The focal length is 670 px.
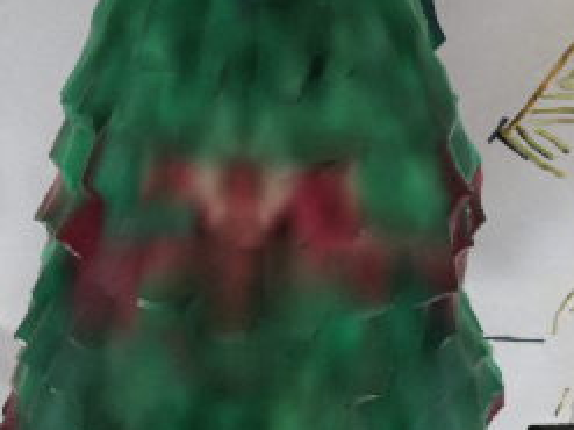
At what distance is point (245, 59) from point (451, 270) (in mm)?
30

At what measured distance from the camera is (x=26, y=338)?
0.083 meters

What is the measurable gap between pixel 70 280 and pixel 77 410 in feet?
0.049

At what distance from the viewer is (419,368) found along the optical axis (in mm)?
74

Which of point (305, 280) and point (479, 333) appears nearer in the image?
point (305, 280)

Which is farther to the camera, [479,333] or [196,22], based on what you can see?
[479,333]

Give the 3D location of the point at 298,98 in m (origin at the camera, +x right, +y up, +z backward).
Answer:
(0.001, 0.011, -0.065)

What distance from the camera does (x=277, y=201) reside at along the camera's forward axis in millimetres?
66

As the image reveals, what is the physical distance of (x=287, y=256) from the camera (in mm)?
67

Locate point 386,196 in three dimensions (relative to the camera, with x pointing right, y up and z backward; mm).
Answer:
(10, 2, -68)

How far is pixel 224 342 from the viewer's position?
0.220ft

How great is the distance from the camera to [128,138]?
6.9 centimetres

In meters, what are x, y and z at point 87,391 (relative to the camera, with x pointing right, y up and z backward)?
(-0.022, -0.019, -0.072)

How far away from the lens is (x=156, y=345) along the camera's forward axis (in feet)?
0.225

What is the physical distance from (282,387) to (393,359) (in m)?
0.013

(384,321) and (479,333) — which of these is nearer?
(384,321)

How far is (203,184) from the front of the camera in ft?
0.218

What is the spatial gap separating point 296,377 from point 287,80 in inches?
1.15

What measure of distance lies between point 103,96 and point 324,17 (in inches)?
0.96

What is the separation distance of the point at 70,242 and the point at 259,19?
3.1 cm

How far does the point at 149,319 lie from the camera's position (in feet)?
0.226
